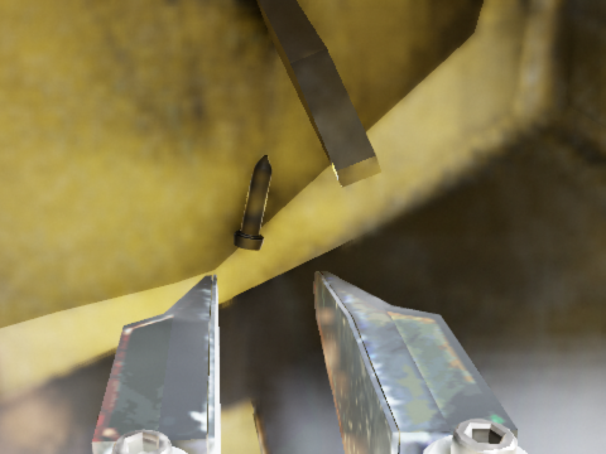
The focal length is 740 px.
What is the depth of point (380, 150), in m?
0.18
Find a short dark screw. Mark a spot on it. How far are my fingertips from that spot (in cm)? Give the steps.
Where the fingertips would meet: pixel (265, 287), depth ~ 13.2 cm
Short dark screw: pixel (255, 203), depth ~ 17.2 cm
Forward = object depth - fingertip depth = 17.2 - 13.2 = 4.0 cm
Right of the fingertips ~ 0.1 cm
Down from the fingertips ~ -1.6 cm
Distance = sqrt(forward**2 + right**2 + down**2) = sqrt(4.0**2 + 0.1**2 + (-1.6)**2) = 4.3 cm
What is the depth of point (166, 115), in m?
0.17
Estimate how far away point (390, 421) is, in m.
0.07
